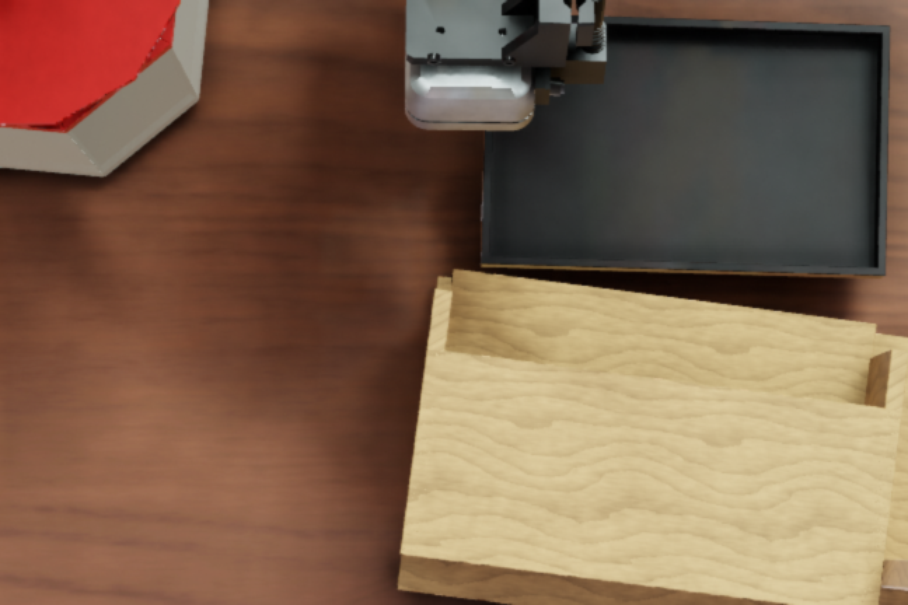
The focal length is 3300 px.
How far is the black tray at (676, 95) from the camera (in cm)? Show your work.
Actual size ≈ 14.5 cm
Edges: (483, 139), (888, 151)
Size in pixels = √((888 − 483)² + (151 − 139)²) = 405 px
Distance = focal length × actual size / size in pixels = 3300 × 14.5 / 405 = 118.1 cm
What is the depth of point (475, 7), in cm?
105.9
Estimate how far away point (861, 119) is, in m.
1.187
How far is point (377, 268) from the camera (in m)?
1.205
